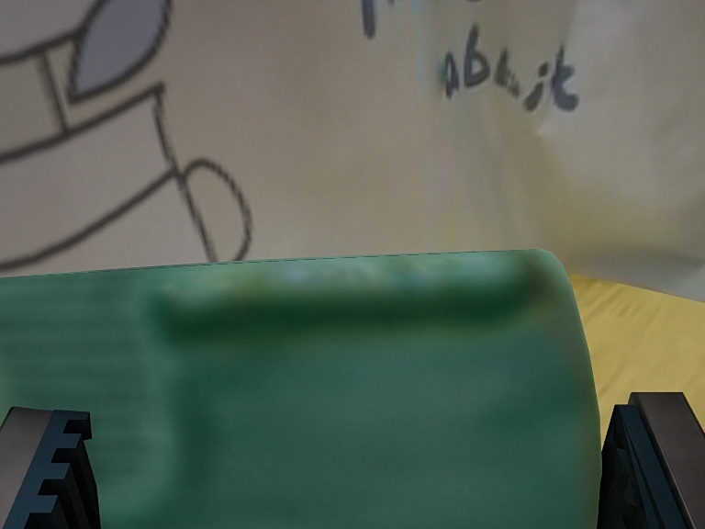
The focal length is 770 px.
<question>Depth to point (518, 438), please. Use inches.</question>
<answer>3.4 in</answer>
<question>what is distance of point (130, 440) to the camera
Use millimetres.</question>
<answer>85 mm</answer>
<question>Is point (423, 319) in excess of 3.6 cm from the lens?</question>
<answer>yes</answer>
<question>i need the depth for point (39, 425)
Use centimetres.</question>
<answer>8.3 cm</answer>
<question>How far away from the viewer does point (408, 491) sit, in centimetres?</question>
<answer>8.6 cm</answer>
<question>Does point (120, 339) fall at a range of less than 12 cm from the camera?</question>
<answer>yes</answer>
